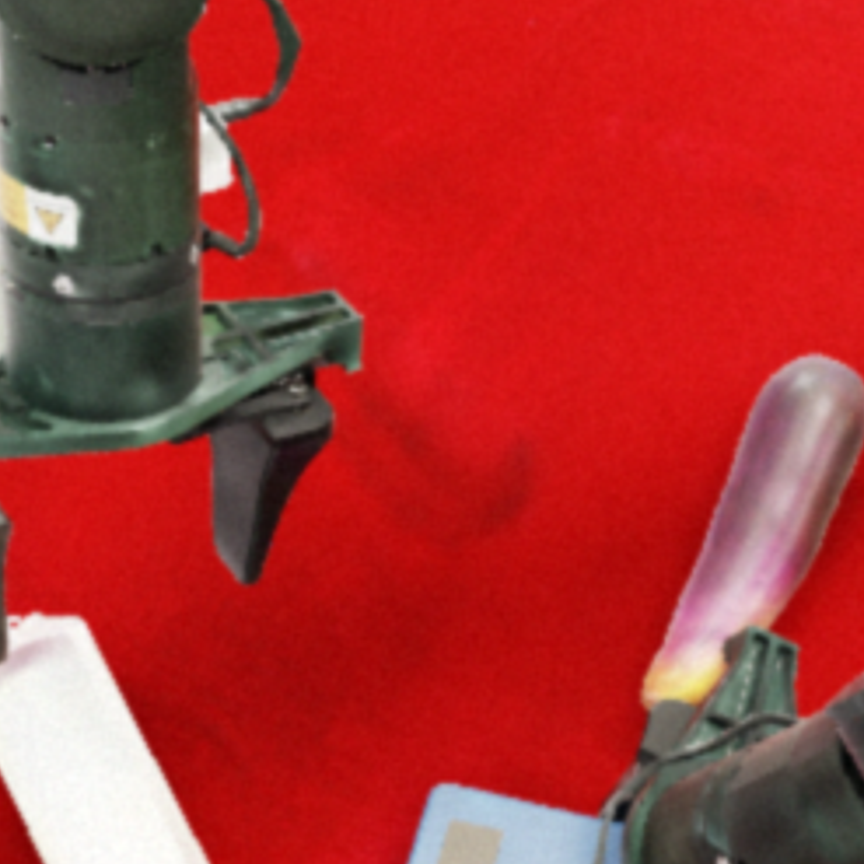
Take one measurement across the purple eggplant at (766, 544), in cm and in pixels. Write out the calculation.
Physical size: about 4.0 cm
Endpoints: (710, 522), (811, 562)
Apparent size = sqrt((811 - 710)^2 + (562 - 522)^2) = 109 px
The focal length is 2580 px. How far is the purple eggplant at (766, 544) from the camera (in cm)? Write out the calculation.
Depth = focal length * physical size / apparent size = 2580 * 4.0 / 109 = 94.7 cm
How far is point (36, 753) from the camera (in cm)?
87.7
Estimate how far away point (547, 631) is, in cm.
95.8
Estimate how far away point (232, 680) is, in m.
0.943
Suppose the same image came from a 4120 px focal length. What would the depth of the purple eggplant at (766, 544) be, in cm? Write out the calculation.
Depth = focal length * physical size / apparent size = 4120 * 4.0 / 109 = 151.2 cm
